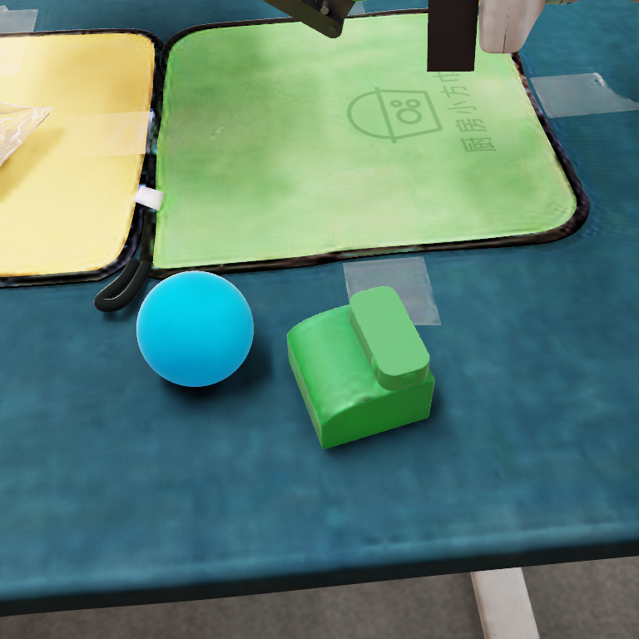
Guess how far pixel (120,447) is from the lens. In centimeters, please. Roughly is fine. Reply in plain English. Pixel (120,447) sits about 43 centimetres away.
what is distance of the green toy block at (387,366) to the camera
In centimeters, please. Roughly is fine. Reply in plain English. 40 centimetres or so.
Length of the straight line joining the green toy block at (387,366) and the blue ball at (190,334)? In centimeters, please. Roughly is fine. Reply in plain English. Approximately 10 centimetres.
Could you figure out which of pixel (299,583) and pixel (65,117) is farther away? Reply in plain English. Pixel (65,117), by depth.
Seen from the camera, which is farther off, pixel (580,556) or pixel (120,106)? Reply in plain English. Pixel (120,106) is the farther one.
